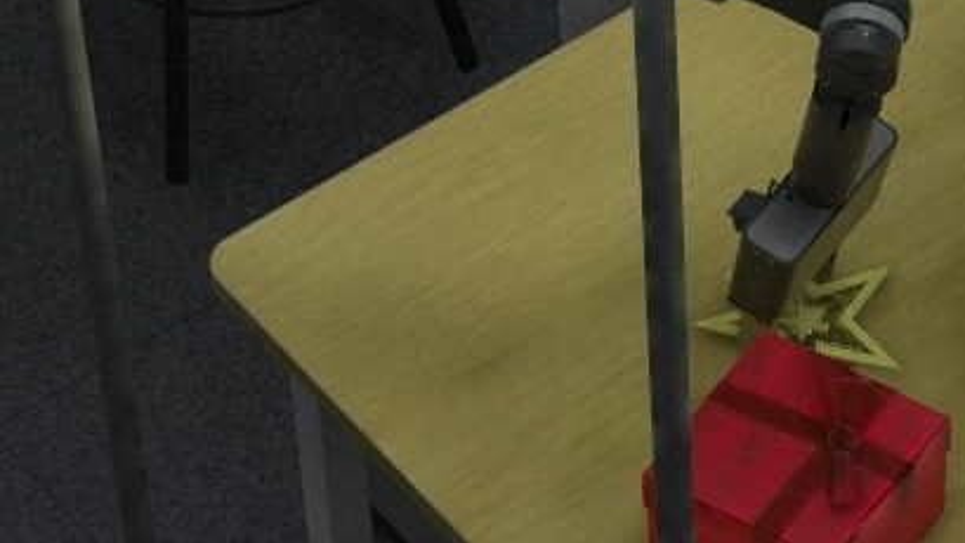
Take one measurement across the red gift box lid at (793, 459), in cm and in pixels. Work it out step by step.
Actual size ≈ 15.7 cm
Edge pixels: (696, 410), (900, 513)
Apparent size = √((900 - 696)² + (513 - 410)²) = 229 px
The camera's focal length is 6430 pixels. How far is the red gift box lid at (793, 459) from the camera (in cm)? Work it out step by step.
Distance = focal length × actual size / apparent size = 6430 × 15.7 / 229 = 440.8 cm
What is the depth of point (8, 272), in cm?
555.1
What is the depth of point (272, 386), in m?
5.473
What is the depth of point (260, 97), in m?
5.678
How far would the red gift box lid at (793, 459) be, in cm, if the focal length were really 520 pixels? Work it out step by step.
Distance = focal length × actual size / apparent size = 520 × 15.7 / 229 = 35.7 cm
